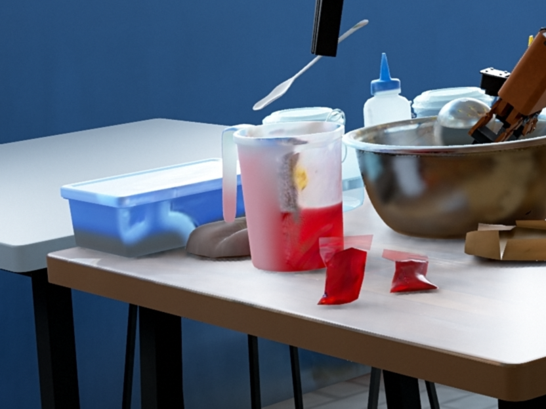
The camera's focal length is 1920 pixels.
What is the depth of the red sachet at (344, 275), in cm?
175.3
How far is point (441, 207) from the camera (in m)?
1.974
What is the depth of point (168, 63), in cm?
343.9
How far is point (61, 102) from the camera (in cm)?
328.3
